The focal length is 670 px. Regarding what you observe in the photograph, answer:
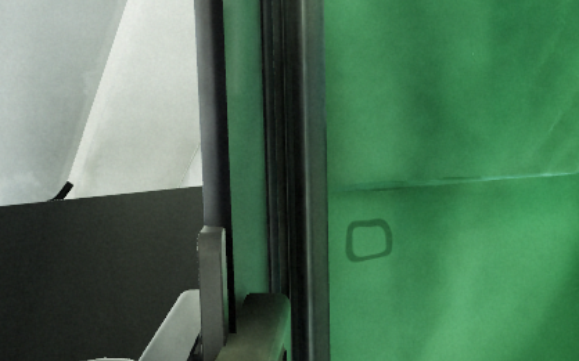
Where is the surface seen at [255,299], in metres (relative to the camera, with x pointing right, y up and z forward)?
(-0.005, -0.019, 0.106)

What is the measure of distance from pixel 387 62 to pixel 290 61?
3.4cm

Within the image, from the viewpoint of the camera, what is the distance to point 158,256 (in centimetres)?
35.4

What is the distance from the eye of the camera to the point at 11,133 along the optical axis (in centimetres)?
52.1

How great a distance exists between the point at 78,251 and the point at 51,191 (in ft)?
0.904

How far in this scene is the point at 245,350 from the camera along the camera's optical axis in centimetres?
8.4

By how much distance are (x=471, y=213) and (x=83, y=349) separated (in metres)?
0.172

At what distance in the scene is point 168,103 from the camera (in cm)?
56.0

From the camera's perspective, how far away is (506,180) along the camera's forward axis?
0.278m

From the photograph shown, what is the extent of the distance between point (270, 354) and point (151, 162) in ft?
1.764

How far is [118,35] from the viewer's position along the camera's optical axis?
0.499m

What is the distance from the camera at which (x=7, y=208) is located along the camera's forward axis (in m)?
0.347

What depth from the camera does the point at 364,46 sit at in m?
0.214

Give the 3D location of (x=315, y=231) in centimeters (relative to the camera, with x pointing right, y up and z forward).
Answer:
(0.8, -1.6, 20.5)

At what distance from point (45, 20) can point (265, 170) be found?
0.319 meters

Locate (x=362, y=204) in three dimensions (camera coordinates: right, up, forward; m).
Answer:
(0.024, -0.008, 0.224)

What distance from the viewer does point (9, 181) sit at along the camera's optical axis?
1.829 ft

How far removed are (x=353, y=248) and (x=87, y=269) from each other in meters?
0.162
